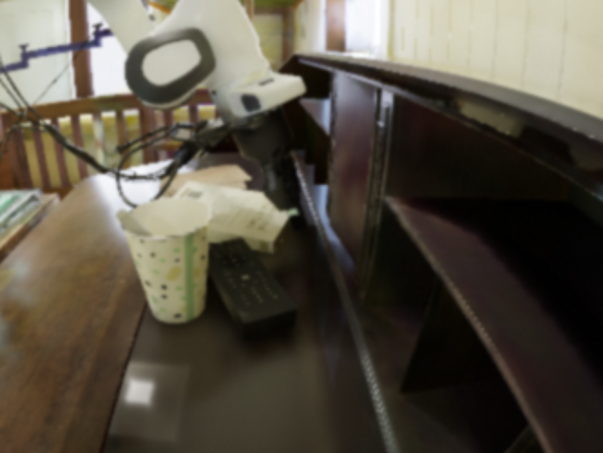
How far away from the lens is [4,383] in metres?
0.27

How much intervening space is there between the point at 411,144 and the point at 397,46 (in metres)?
0.77

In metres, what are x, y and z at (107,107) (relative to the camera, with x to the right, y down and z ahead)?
(-0.746, -0.477, 1.273)

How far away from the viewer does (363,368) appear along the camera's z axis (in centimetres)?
32.4

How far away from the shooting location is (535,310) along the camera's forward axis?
0.635 ft

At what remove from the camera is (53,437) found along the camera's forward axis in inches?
8.81

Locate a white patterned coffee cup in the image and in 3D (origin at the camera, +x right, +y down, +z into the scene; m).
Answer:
(176,220), at (-0.132, -0.007, 0.381)

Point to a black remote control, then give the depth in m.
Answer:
(239, 269), 0.412 m

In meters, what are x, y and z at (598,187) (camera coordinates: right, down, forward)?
(0.107, -0.015, 0.104)

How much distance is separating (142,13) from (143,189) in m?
0.37

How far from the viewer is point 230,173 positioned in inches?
29.38

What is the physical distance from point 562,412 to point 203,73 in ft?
1.47

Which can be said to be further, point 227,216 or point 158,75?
point 227,216

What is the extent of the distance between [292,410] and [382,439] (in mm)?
78

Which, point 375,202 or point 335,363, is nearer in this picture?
point 335,363

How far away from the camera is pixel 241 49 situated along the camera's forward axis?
417 mm

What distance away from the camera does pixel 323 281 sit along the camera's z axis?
0.44m

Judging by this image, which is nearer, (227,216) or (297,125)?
(227,216)

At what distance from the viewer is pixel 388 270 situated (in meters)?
0.38
